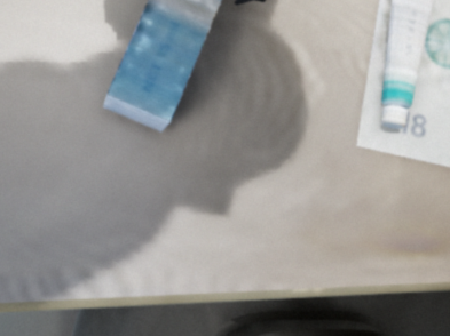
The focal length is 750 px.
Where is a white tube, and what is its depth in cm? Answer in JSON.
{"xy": [416, 15], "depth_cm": 50.5}
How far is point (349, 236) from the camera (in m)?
0.489
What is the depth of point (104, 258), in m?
0.449
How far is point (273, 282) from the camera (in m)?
0.473
